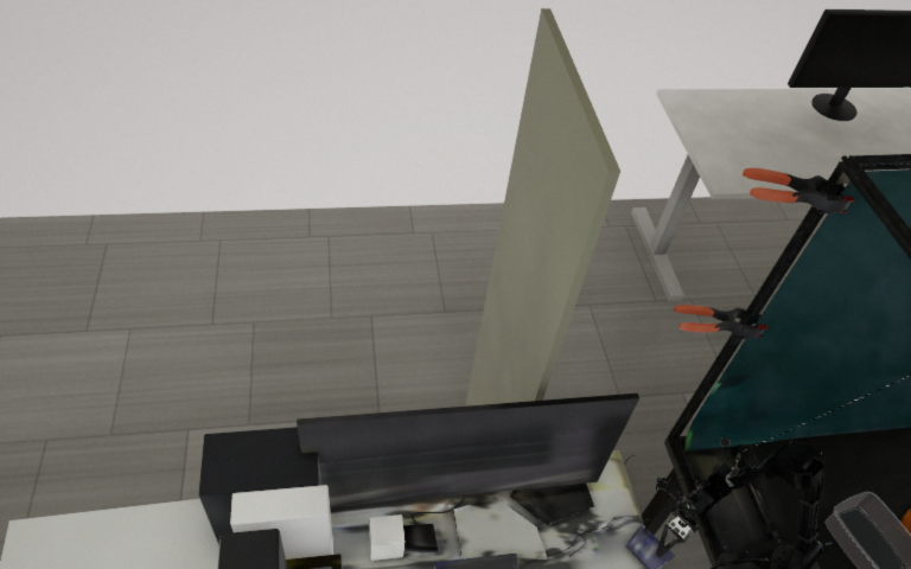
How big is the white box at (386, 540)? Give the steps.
Real span ~ 10.7 cm
Endpoints: (384, 516), (388, 558)
Apparent span = sqrt((388 - 384)**2 + (558 - 516)**2) = 42 px
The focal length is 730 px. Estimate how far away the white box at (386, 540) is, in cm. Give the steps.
Distance from the camera = focal length * real span / apparent span = 730 * 10.7 / 42 = 186.0 cm
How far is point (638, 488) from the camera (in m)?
2.77
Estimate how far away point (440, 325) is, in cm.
319.5
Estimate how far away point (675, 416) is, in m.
3.00
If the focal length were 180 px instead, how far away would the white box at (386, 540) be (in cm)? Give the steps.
Distance from the camera = focal length * real span / apparent span = 180 * 10.7 / 42 = 45.9 cm
